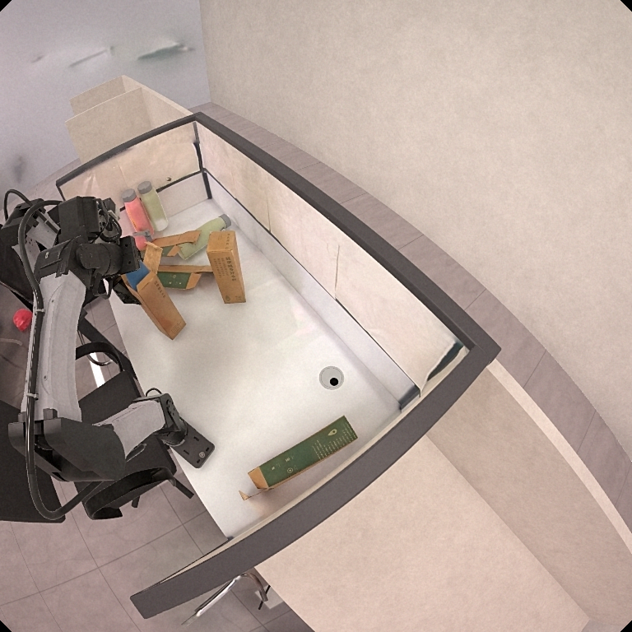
Input: Any idea how far the cardboard box @ [165, 243] is from the standing green bottle @ [149, 206]? Reply in plain English.
Output: Measured point to point, the cardboard box @ [165, 243] and the standing green bottle @ [149, 206] are 15.1 cm apart.
Input: Depth of the open box @ [322, 439] from the viewer? Reply in plain English.
Output: The open box @ [322, 439] has a depth from the camera of 56.7 cm.
Input: I'm curious how wide the standing brown box @ [219, 249] is. Reply in plain English.
Output: The width of the standing brown box @ [219, 249] is 6.9 cm.
